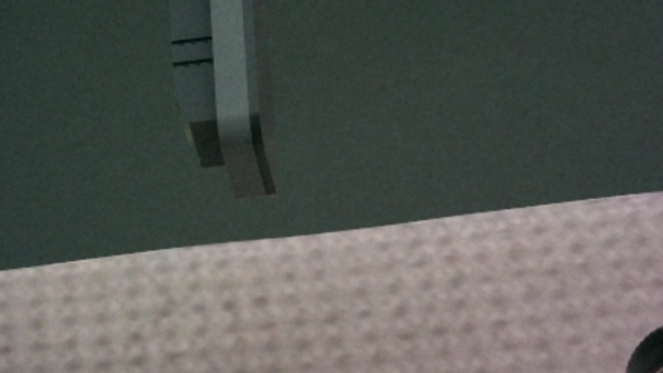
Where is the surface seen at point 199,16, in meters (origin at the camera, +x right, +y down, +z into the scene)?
(-0.021, -0.027, 0.549)

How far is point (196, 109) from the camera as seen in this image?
54.0 cm

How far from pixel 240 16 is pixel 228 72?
10 mm

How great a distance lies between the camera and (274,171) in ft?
1.795

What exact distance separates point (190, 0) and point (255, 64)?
0.019 m

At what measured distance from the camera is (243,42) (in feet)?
1.773

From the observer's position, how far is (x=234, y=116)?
0.534 m

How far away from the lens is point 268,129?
0.545 metres

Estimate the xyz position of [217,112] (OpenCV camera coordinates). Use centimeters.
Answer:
(-1.8, -1.1, 53.5)

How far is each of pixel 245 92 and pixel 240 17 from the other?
1.4 cm

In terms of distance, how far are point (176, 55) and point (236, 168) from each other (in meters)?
0.021

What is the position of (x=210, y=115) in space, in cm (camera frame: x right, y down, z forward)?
(-1.9, -1.1, 53.9)

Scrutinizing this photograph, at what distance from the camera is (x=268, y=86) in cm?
55.5

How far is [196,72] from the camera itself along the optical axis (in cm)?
54.4

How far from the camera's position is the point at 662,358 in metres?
0.705

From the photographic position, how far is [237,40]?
54.1 centimetres
